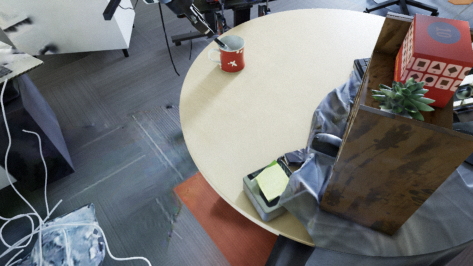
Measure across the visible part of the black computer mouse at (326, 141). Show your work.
Actual size: about 5.8 cm
Edges: (322, 153), (329, 134)
Size in the image = sqrt((329 - 322)^2 + (153 - 134)^2) = 20 px
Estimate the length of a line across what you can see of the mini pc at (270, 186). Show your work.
Actual size: about 11.9 cm
Edges: (260, 168), (284, 212)
Size in the image = sqrt((284 - 260)^2 + (212 - 168)^2) = 50 px
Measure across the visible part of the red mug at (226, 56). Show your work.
Actual size: about 12.5 cm
Edges: (226, 35), (226, 72)
Size in the image = 72 - 35 = 37 px
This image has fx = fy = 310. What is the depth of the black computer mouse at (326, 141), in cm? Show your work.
Distance = focal length * actual size / size in the image = 310 * 5.8 / 20 = 89.9 cm
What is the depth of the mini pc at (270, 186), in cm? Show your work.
Distance = focal length * actual size / size in the image = 310 * 11.9 / 50 = 73.8 cm
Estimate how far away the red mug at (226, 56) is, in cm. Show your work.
Distance = focal length * actual size / size in the image = 310 * 12.5 / 37 = 104.7 cm
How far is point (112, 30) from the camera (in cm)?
214.6
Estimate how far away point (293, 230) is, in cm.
73.0
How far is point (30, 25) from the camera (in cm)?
206.4
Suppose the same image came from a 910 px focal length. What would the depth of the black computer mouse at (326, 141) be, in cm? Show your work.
Distance = focal length * actual size / size in the image = 910 * 5.8 / 20 = 263.9 cm
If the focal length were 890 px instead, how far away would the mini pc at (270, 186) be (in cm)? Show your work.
Distance = focal length * actual size / size in the image = 890 * 11.9 / 50 = 211.8 cm
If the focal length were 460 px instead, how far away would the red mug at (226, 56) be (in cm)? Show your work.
Distance = focal length * actual size / size in the image = 460 * 12.5 / 37 = 155.4 cm
